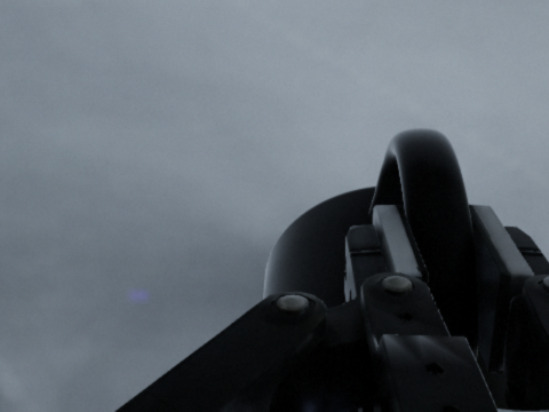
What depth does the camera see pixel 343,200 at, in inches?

8.9

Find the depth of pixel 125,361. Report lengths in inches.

11.6

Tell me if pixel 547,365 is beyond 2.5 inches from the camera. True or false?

true

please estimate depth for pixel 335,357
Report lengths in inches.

4.7

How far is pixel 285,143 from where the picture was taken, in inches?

11.5

